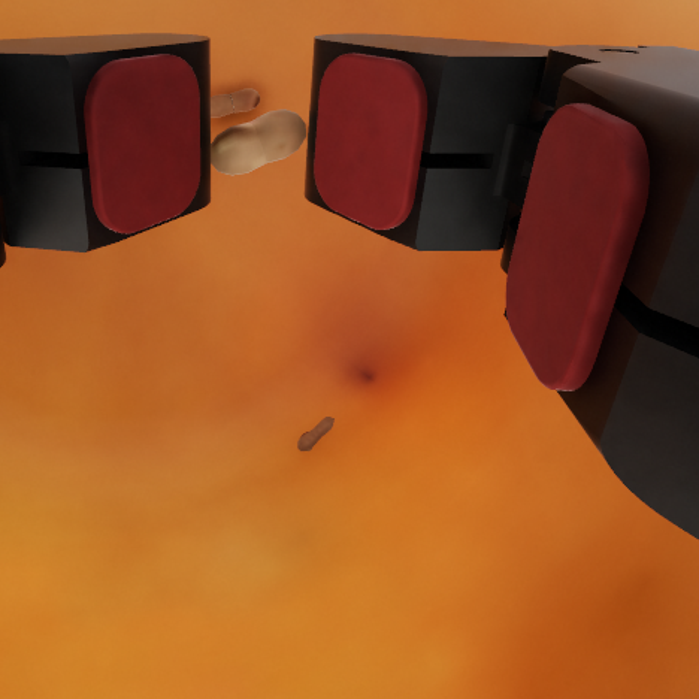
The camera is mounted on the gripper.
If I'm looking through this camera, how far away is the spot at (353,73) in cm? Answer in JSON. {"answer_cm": 12.1}
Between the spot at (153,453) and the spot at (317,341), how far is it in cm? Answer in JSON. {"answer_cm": 10.9}
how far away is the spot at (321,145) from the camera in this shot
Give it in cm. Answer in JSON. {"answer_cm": 13.5}
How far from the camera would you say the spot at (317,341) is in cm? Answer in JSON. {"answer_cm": 34.2}
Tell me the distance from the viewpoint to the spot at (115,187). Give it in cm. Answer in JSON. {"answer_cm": 10.9}
